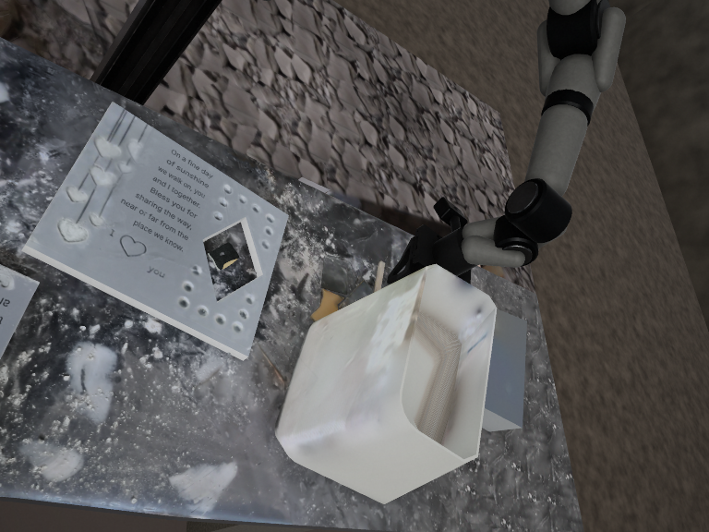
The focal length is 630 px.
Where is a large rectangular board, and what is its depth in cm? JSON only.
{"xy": [150, 191], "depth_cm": 79.2}
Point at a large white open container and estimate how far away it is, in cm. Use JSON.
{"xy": [354, 384], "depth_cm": 69.9}
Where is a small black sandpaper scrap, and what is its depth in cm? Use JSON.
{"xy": [228, 253], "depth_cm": 84.5}
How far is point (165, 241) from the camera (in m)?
0.776
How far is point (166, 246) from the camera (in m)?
0.775
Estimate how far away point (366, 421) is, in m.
0.649
